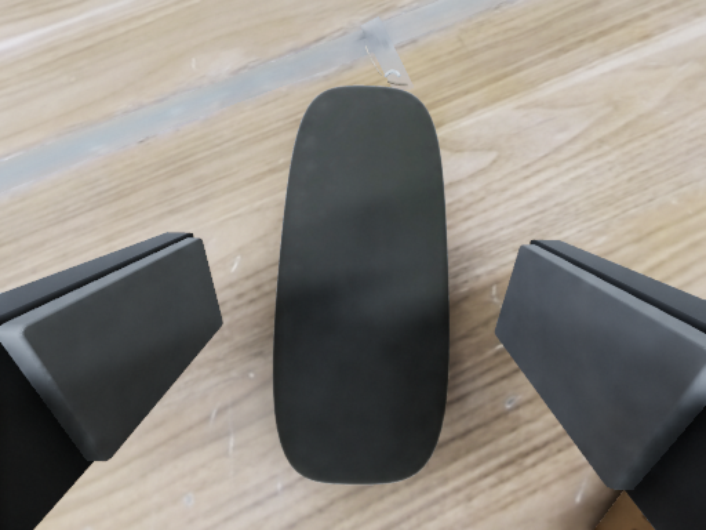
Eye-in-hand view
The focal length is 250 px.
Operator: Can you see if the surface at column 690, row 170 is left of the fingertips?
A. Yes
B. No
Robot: B
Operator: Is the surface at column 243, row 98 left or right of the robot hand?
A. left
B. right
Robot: A
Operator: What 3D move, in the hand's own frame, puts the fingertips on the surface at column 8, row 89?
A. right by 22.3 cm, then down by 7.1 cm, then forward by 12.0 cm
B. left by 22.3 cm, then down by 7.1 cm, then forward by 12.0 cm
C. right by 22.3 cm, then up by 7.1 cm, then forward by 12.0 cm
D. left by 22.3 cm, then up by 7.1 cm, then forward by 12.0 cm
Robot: D
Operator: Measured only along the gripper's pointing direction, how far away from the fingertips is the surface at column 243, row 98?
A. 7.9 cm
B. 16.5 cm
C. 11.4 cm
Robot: C
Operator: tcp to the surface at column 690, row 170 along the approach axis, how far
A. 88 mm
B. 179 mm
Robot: A
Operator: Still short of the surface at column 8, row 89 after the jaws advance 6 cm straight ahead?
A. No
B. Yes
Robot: B
